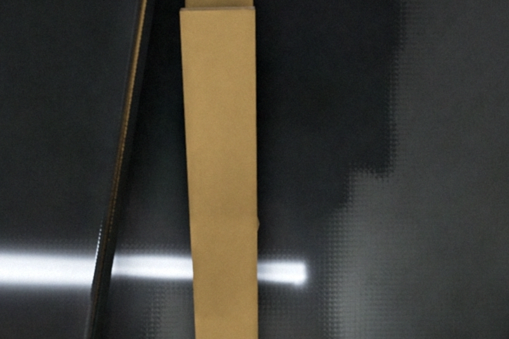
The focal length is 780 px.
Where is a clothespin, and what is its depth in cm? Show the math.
Pixel: (234, 327)
Endpoints: (189, 216), (256, 215)
Apparent span = √((256 − 189)² + (216 − 215)²) = 67 px
Actual span ≈ 1.0 cm
Distance from the camera = focal length × actual span ÷ apparent span = 780 × 1.0 ÷ 67 = 11.6 cm
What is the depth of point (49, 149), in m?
0.11
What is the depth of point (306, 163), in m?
0.13
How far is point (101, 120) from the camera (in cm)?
11.0
